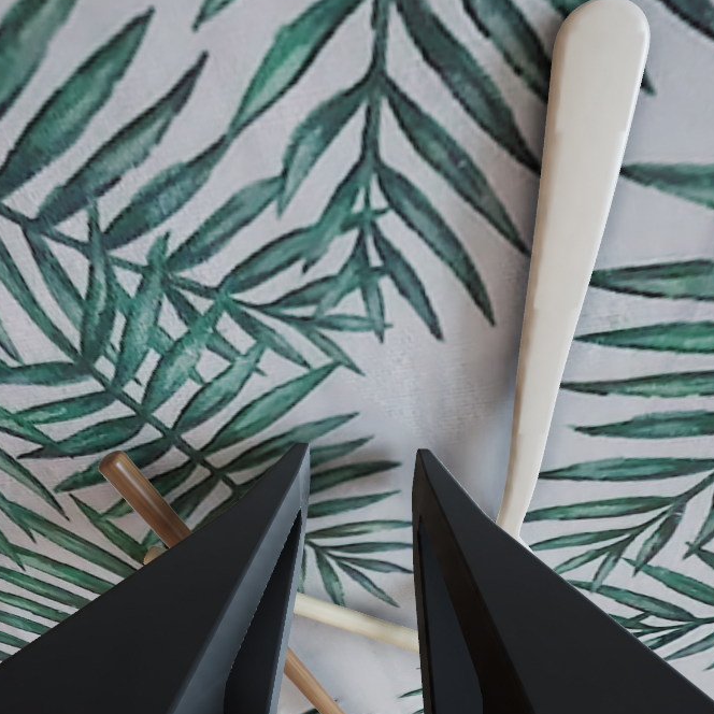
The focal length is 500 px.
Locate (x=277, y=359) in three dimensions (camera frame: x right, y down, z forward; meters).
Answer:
(-0.017, 0.001, 0.106)

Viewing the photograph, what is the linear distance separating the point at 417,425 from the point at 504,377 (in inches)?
0.86

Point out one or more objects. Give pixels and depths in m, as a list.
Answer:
- fork [594,76]: 0.075 m
- light wooden chopstick [315,613]: 0.139 m

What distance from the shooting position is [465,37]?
0.077m

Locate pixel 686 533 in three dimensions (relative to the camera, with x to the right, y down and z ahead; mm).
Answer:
(84, 45, 125)

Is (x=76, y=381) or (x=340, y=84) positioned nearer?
(x=340, y=84)

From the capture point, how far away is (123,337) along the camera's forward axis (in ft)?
0.344

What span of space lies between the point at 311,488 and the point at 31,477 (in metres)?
0.070

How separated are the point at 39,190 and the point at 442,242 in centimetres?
7.3

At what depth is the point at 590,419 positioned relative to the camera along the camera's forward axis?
109 mm

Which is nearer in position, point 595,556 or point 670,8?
point 670,8

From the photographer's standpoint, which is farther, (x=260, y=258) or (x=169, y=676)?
(x=260, y=258)

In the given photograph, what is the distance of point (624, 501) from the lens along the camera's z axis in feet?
0.395

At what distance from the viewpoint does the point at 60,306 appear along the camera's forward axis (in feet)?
0.335

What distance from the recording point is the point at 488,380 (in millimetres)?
106

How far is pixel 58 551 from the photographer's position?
13.9 cm

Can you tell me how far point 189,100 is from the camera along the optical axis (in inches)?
3.26

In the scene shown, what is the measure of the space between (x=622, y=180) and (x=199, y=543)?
0.088 metres
